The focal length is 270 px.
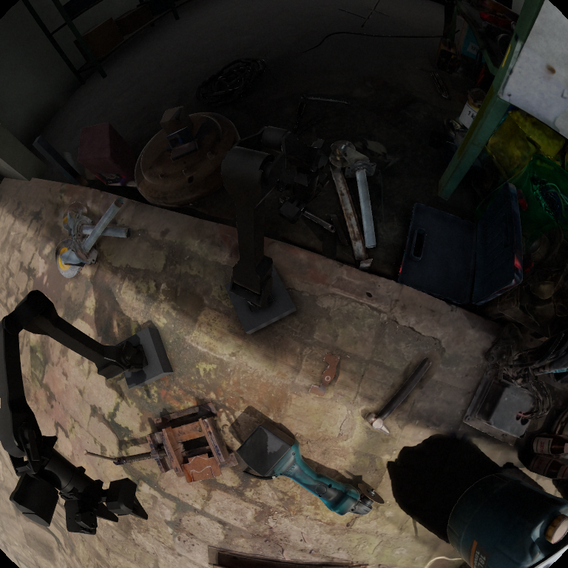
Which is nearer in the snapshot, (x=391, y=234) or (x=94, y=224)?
(x=391, y=234)

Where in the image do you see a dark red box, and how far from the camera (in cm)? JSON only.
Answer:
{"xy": [105, 165], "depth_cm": 81.5}

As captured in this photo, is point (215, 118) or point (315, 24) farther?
point (315, 24)

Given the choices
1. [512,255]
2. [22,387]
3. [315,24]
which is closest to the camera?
[22,387]

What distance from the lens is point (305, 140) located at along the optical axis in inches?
36.67

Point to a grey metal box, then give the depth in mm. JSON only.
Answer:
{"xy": [501, 420], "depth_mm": 469}

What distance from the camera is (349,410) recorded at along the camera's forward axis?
0.63 m

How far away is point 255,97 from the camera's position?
1.05 m

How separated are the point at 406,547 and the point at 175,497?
2.379 feet

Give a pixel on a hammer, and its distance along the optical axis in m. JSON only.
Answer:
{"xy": [377, 424], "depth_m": 0.584}

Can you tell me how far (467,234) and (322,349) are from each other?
2.040 feet

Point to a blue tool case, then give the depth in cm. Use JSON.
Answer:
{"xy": [455, 256], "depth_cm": 73.2}

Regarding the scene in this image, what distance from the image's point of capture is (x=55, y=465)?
22.5cm

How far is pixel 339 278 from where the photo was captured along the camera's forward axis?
26.76 inches

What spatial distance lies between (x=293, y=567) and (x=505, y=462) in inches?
28.29

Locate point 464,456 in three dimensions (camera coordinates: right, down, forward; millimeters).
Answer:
(515, 494, 530)

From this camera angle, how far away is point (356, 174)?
2.658 feet

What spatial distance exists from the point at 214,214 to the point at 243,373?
528 millimetres

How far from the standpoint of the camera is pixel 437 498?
1.654ft

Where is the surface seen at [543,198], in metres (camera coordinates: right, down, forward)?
(0.695, -0.228, 0.447)

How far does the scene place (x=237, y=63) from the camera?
1180 mm

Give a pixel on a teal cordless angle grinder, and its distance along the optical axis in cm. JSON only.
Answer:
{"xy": [276, 458], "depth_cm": 54.1}

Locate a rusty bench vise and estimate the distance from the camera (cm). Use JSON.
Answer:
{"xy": [167, 461], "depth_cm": 59.3}
